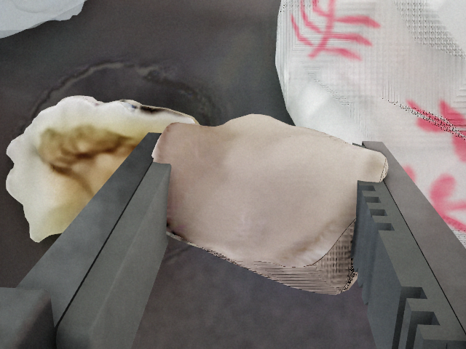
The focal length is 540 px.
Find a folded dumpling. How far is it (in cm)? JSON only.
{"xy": [287, 229], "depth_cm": 7.9}
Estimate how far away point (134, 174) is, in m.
0.08
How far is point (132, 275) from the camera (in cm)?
5.9
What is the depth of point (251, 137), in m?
0.09
